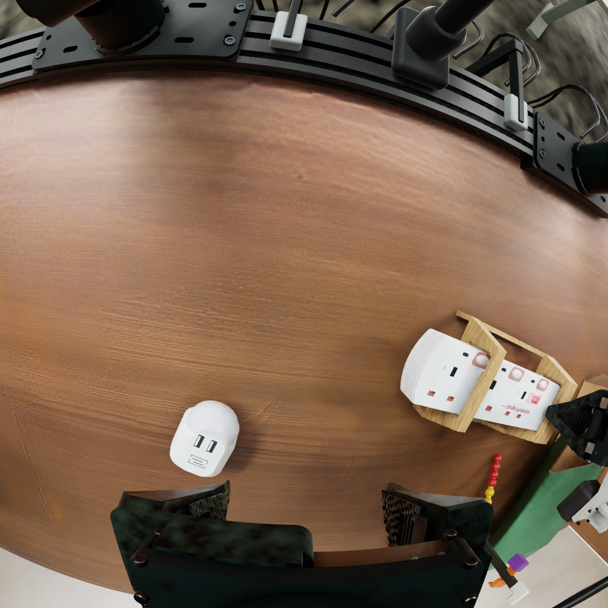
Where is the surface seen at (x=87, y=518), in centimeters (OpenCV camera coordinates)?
(-28.9, 28.1, 28.3)

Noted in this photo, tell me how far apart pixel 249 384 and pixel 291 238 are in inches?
5.19

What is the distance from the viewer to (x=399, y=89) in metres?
0.217

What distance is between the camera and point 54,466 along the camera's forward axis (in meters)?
0.261

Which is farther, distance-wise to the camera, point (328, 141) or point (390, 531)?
point (328, 141)

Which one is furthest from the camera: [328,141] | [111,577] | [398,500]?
[111,577]

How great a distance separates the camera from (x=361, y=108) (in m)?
0.236

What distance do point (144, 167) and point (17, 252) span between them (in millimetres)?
153

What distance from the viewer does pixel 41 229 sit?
0.214 meters

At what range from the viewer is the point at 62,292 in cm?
22.9

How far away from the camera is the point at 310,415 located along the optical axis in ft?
0.952

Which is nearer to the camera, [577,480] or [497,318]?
[497,318]

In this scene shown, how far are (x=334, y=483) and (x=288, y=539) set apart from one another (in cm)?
27.6

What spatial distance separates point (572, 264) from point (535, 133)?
179mm

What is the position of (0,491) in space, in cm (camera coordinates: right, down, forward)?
(-45.4, 27.3, 25.6)

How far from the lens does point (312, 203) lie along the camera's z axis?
0.249m

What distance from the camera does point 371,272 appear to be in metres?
0.269
